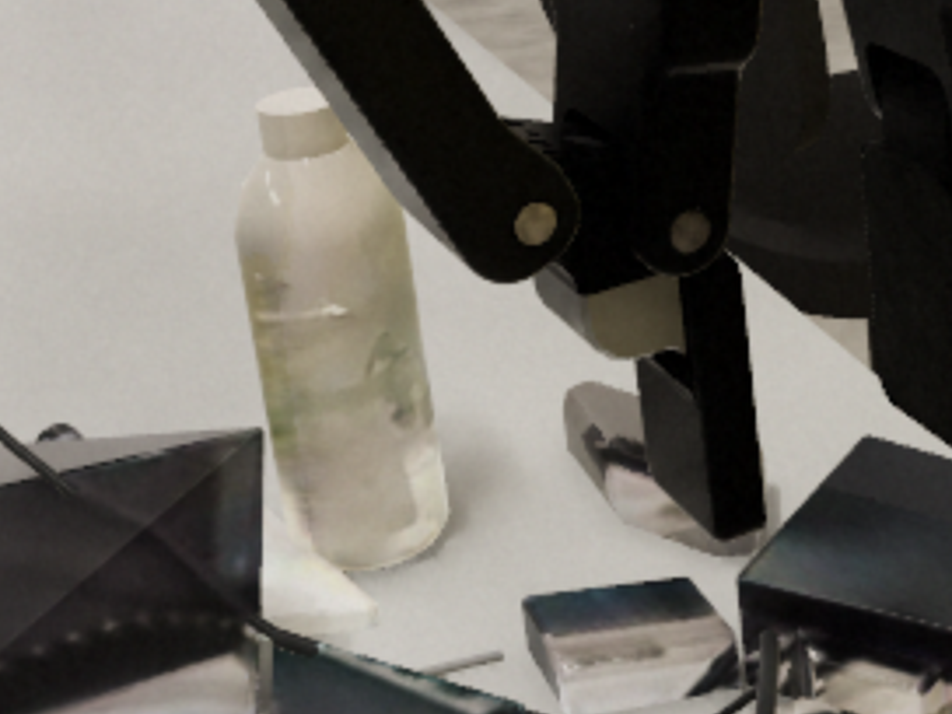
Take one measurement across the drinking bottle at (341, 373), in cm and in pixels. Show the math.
True size ≈ 21.1 cm
Edges: (298, 88), (372, 570)
Size in pixels = √((372 - 298)² + (570 - 88)²) = 488 px
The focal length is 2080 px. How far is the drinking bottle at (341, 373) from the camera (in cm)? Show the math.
Depth = focal length × true size / size in pixels = 2080 × 21.1 / 488 = 89.9 cm
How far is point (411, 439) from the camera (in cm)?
89.3
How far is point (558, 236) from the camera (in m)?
0.23
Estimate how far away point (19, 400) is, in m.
1.11
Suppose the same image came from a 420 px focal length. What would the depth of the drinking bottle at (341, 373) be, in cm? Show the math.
Depth = focal length × true size / size in pixels = 420 × 21.1 / 488 = 18.2 cm
